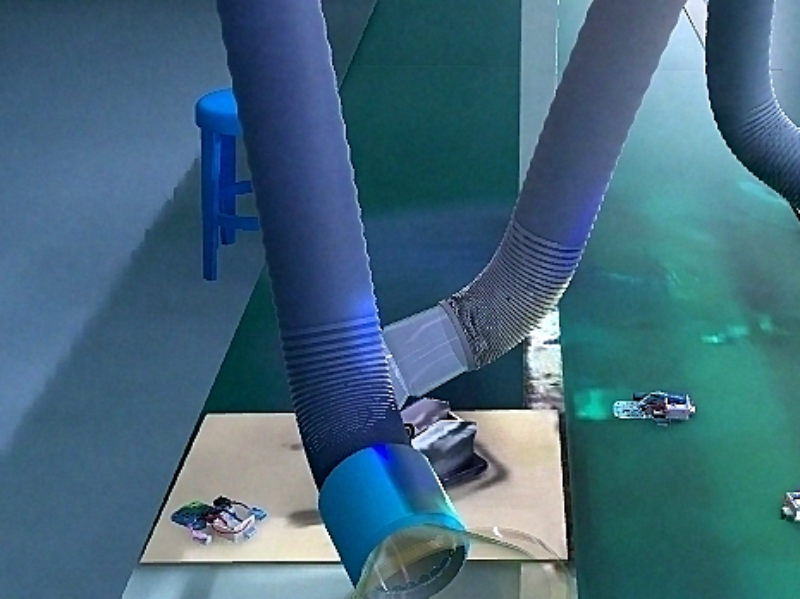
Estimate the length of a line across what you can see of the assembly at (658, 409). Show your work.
Physical span ≈ 8.8 cm
Edge pixels: (614, 409), (694, 409)
Span in the image = 694 - 614 = 80 px
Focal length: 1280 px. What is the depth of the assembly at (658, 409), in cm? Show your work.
Depth = focal length · physical span / span in the image = 1280 · 8.8 / 80 = 140.8 cm
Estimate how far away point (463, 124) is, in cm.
231.5
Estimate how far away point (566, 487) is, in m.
1.28
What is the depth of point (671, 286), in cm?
172.2
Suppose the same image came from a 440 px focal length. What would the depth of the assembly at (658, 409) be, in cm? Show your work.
Depth = focal length · physical span / span in the image = 440 · 8.8 / 80 = 48.4 cm
